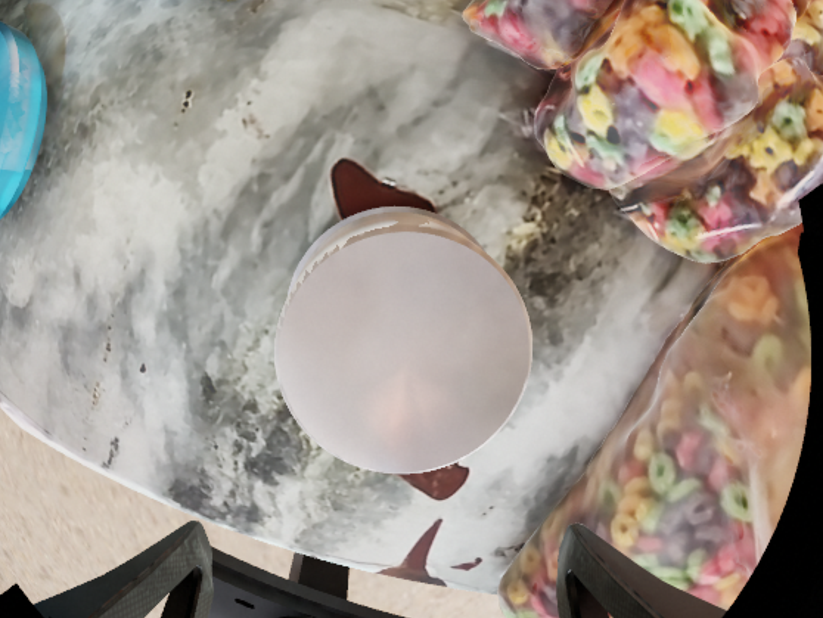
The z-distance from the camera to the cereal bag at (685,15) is 9 cm.
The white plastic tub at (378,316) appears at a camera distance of 14 cm.
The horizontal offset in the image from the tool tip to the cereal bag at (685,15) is 10 cm right.
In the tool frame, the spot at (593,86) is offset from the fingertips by 8 cm right, 13 cm up and 8 cm forward.
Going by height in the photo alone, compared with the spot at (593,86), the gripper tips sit lower.
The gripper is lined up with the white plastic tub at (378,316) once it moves 0 cm left and 4 cm up.
